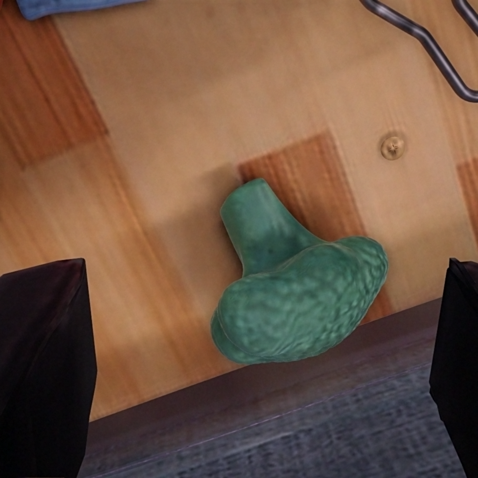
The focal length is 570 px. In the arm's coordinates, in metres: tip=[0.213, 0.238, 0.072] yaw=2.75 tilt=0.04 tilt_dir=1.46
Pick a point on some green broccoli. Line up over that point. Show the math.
Green broccoli: at (310, 299)
Where the gripper would land: (252, 195)
Offset right in the image ≈ 0.014 m
Offset up in the image ≈ -0.017 m
Image right, in the arm's axes = (cos(yaw), sin(yaw)) = (cos(2.75), sin(2.75)) = (-0.924, 0.382)
Image up, in the arm's axes = (-sin(yaw), cos(yaw)) = (-0.382, -0.924)
Move = offset right · image right + offset up · image up = 0.014 · (-0.924, 0.382) + (-0.017) · (-0.382, -0.924) = (-0.006, 0.021) m
Goal = tip + move = (0.213, 0.238) + (-0.006, 0.021) = (0.207, 0.259) m
Distance to move = √((-0.006)² + 0.021²) = 0.022 m
Already lined up (within 0.02 m)? 0.022 ≥ 0.02, so no
